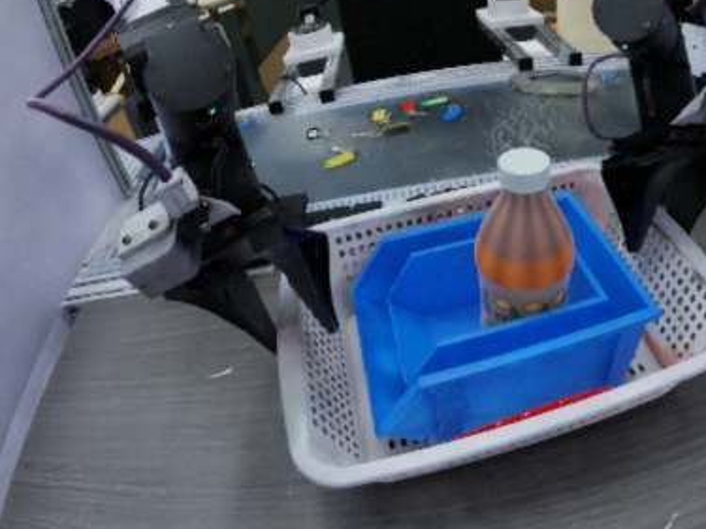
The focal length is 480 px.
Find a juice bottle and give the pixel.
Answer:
[513,241]

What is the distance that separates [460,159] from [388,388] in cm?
41.1

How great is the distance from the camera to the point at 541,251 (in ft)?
1.045

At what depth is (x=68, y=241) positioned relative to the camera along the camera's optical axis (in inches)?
27.81

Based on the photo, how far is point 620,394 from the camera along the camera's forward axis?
264mm

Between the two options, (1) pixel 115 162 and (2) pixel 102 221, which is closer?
(2) pixel 102 221

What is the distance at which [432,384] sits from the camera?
0.312m

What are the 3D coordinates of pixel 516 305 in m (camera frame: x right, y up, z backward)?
(0.125, -0.033, -0.353)

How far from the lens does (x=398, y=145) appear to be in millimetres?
760

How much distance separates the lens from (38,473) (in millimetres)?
441

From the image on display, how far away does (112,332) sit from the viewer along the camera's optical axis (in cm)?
59.0

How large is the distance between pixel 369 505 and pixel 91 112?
82.2cm

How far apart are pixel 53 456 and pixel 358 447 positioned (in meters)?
0.370

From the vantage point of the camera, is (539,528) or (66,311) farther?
(66,311)

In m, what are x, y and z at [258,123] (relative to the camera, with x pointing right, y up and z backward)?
(-0.204, 0.294, -0.973)

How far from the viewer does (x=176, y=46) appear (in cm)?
26.1

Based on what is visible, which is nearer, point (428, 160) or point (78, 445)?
point (78, 445)

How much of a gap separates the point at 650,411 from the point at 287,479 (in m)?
0.321
